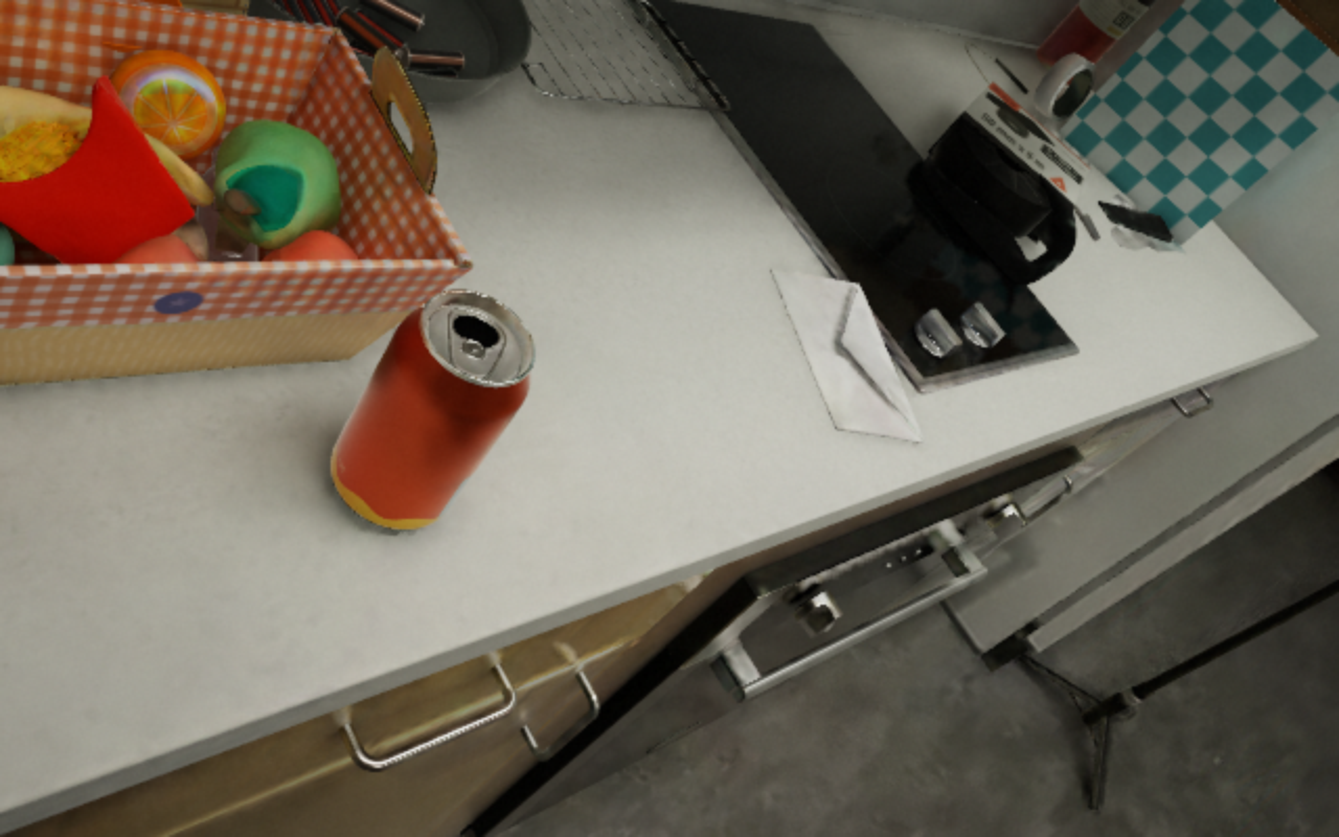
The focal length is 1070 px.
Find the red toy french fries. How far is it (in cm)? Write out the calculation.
Position in the image: (122, 191)
Edge pixels: (16, 231), (150, 145)
Apparent size = sqrt((150 - 16)^2 + (231 - 145)^2) = 159 px
Real size: about 6.8 cm
Depth = focal length * real size / apparent size = 1070 * 6.8 / 159 = 45.8 cm
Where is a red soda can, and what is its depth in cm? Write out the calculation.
Position in the image: (411, 457)
Edge pixels: (374, 525), (495, 299)
Apparent size = sqrt((495 - 374)^2 + (525 - 299)^2) = 256 px
Real size: about 12.6 cm
Depth = focal length * real size / apparent size = 1070 * 12.6 / 256 = 52.7 cm
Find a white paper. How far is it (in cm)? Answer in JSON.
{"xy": [835, 346], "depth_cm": 85.0}
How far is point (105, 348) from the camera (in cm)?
47.6
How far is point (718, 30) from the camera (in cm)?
109.3
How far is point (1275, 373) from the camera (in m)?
1.65
